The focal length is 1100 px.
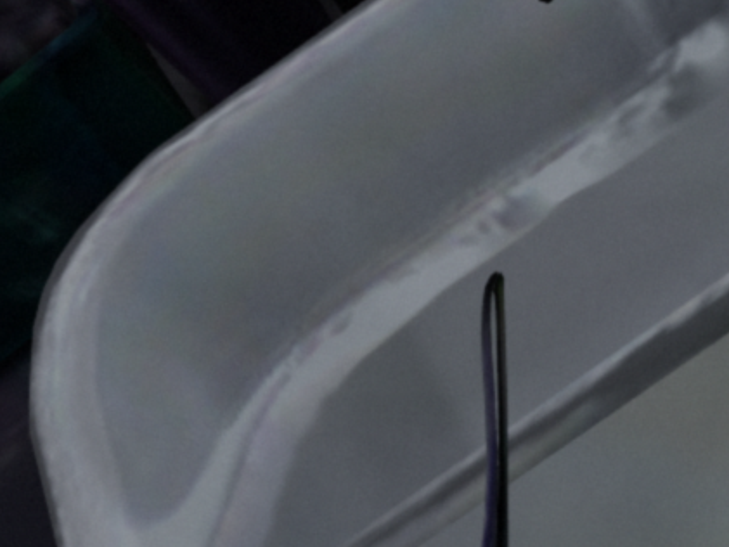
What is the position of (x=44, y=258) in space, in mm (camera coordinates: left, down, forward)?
(488, -23, 1719)

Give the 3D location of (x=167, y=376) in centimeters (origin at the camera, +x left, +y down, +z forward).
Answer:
(14.3, 7.5, 81.3)

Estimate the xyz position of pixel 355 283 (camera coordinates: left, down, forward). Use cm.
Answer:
(0.7, 0.8, 91.9)

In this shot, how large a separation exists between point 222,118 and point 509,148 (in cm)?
23.3

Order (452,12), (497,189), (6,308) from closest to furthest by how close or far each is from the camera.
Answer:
(452,12), (497,189), (6,308)

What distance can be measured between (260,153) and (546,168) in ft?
0.79

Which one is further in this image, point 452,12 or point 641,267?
point 641,267

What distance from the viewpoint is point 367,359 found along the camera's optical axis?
0.92 metres

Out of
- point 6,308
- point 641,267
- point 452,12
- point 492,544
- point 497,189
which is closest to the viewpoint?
point 492,544

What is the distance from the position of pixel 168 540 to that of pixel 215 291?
214mm

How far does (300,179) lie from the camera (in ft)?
2.77

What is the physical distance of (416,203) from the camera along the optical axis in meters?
0.89

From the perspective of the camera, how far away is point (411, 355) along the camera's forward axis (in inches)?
35.52

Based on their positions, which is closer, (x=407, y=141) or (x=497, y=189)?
(x=407, y=141)

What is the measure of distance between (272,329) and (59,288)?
0.17 metres

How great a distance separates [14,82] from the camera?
4.735ft

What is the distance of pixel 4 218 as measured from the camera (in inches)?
63.88

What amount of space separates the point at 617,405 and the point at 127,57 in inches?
45.53

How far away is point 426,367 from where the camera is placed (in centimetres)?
89.1

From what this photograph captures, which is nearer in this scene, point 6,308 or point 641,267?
point 641,267

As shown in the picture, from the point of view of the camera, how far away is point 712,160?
33.77 inches

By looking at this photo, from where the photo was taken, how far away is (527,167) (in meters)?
0.90

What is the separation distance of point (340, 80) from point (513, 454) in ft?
1.07
